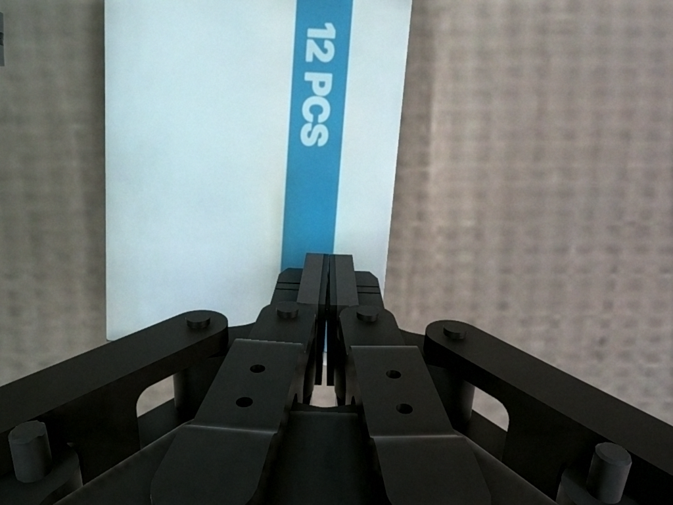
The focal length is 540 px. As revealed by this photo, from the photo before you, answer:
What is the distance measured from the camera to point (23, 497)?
7.7 centimetres

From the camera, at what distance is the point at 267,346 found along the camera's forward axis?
0.309 feet

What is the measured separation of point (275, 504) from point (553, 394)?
0.052 m

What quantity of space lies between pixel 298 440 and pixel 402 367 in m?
0.021

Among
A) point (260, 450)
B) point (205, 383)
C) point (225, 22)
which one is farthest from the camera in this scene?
point (225, 22)

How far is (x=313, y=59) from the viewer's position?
0.173 m

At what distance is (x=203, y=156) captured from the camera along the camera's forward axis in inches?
7.00

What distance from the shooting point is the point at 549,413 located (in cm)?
9.0

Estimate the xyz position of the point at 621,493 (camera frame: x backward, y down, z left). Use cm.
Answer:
(-8.0, 3.6, -4.2)

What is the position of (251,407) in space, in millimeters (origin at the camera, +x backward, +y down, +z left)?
(-78, 22, 12)

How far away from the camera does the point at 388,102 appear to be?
0.577 feet

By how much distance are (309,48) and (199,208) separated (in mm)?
63

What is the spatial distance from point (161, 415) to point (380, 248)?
95 mm

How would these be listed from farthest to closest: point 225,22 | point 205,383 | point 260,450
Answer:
1. point 225,22
2. point 205,383
3. point 260,450

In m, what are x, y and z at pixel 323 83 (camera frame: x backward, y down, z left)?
(-0.174, -0.055, 0.004)

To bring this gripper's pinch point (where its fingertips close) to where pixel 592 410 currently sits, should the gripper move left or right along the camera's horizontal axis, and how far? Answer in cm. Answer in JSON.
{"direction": "right", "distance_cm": 4.5}

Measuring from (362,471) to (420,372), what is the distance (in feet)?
0.065

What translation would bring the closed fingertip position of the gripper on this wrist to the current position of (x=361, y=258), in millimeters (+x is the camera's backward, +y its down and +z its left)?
(-29, -10, -11)

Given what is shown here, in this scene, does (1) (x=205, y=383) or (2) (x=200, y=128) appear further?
(2) (x=200, y=128)

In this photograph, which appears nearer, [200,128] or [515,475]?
[515,475]

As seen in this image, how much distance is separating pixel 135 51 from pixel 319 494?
15.2 centimetres

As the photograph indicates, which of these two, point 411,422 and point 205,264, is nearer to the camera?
point 411,422

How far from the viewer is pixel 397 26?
171mm

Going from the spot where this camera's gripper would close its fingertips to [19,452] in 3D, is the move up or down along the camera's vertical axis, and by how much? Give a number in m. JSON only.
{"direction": "down", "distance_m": 0.017}

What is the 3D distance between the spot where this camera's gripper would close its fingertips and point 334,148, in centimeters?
5.1

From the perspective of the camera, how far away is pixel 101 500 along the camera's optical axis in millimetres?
69

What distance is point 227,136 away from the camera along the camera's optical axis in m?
0.177
